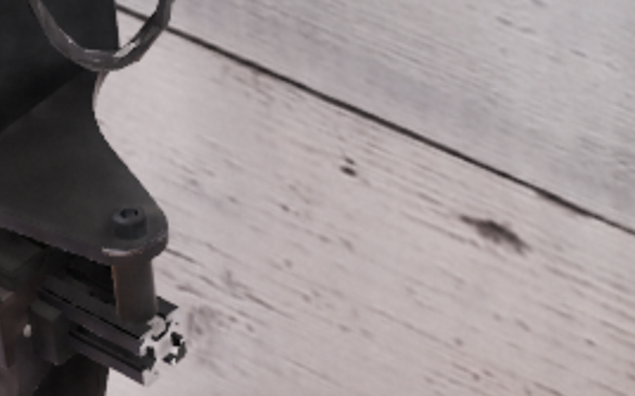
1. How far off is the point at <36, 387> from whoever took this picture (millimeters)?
That's 613 millimeters.
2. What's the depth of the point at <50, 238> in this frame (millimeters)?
That's 587 millimeters.
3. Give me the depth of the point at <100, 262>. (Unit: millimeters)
584 millimeters.
